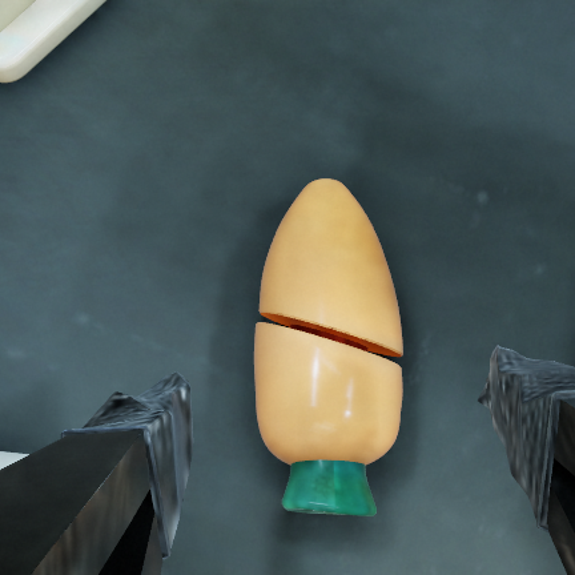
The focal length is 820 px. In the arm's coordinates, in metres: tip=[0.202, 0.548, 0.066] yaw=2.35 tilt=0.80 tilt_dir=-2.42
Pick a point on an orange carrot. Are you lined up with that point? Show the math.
Orange carrot: pixel (325, 381)
Going straight down, the gripper lands at: (319, 403)
Offset right in the picture: about 0.001 m
Offset up in the picture: about 0.005 m
Picture right, in the arm's axes = (cos(yaw), sin(yaw)) = (cos(2.35), sin(2.35)) = (-0.703, 0.711)
Picture up, in the arm's axes = (-sin(yaw), cos(yaw)) = (-0.711, -0.703)
Move = offset right * picture right + offset up * picture up = 0.001 * (-0.703, 0.711) + 0.005 * (-0.711, -0.703) = (-0.004, -0.003) m
Target = tip + move = (0.202, 0.548) + (-0.004, -0.003) = (0.198, 0.545) m
Length of the move = sqrt((-0.004)^2 + (-0.003)^2) = 0.005 m
Lined up (within 0.02 m)? 0.005 < 0.02, so yes
